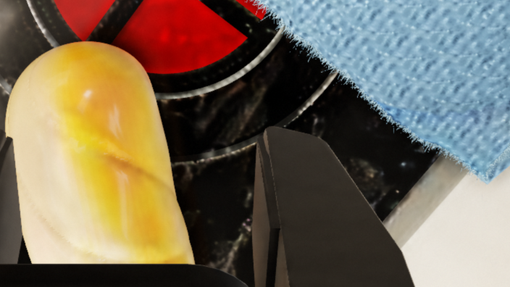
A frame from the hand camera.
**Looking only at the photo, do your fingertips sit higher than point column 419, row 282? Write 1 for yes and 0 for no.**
1.

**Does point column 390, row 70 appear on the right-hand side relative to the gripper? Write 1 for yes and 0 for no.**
1

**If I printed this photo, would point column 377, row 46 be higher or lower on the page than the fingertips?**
In the photo, point column 377, row 46 appears higher than the fingertips.

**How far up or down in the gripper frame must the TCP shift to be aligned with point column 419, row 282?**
You need 6 cm down.

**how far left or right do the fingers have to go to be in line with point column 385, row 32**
About 5 cm to the right.

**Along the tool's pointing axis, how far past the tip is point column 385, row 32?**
Approx. 5 cm.

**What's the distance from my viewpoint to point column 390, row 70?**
It's roughly 18 cm from the lens.

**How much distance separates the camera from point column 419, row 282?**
Looks like 20 cm.

